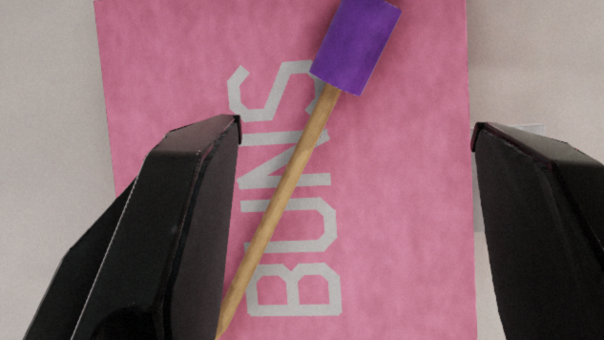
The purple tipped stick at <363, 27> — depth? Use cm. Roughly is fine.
13 centimeters.
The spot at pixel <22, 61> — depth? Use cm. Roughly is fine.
20 centimeters.
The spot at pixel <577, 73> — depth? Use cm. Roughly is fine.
18 centimeters.
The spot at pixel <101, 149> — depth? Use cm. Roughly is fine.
20 centimeters.
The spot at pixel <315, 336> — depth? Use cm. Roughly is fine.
15 centimeters.
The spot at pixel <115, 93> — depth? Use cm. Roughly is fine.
15 centimeters.
